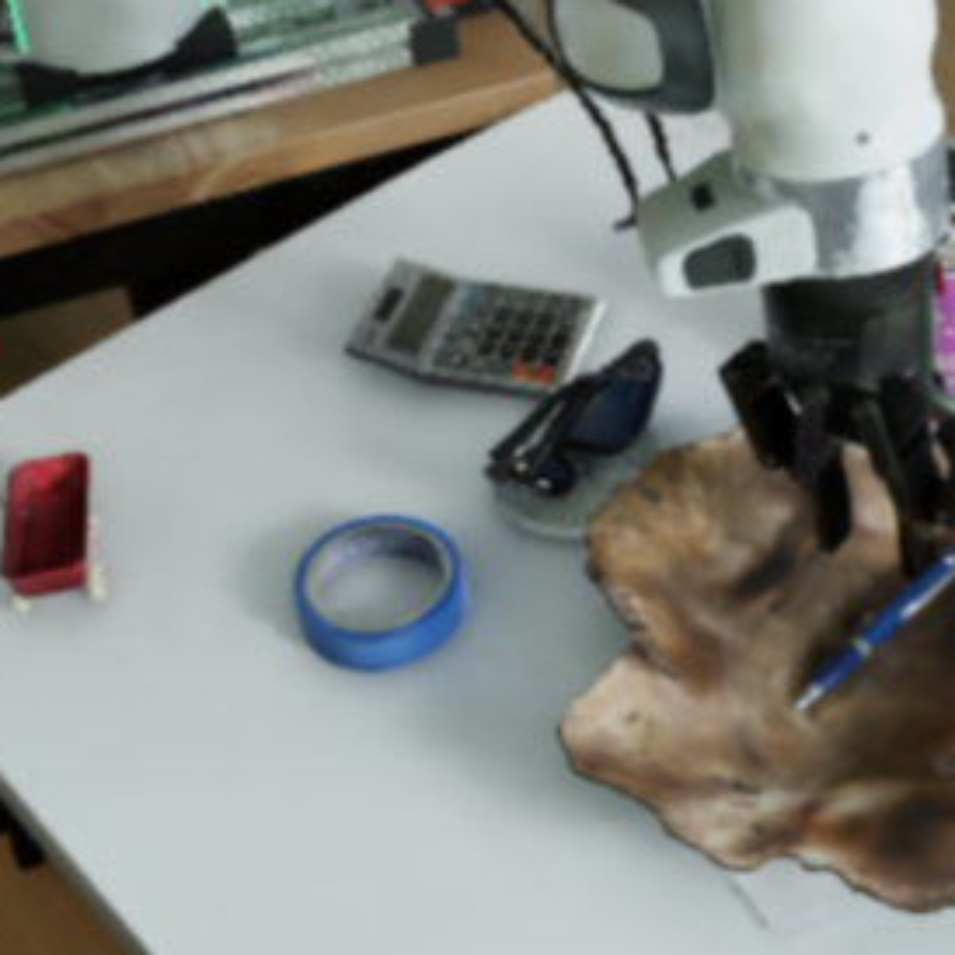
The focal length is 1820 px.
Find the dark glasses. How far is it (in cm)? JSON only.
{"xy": [632, 385], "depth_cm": 106.9}
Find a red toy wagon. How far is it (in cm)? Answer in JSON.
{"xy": [33, 517], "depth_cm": 106.5}
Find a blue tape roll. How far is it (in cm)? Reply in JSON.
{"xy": [325, 555], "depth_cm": 100.7}
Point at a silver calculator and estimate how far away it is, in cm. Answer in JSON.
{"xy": [440, 308], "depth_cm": 117.9}
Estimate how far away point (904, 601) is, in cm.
90.7
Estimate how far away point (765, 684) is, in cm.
88.9
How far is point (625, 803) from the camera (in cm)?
86.6
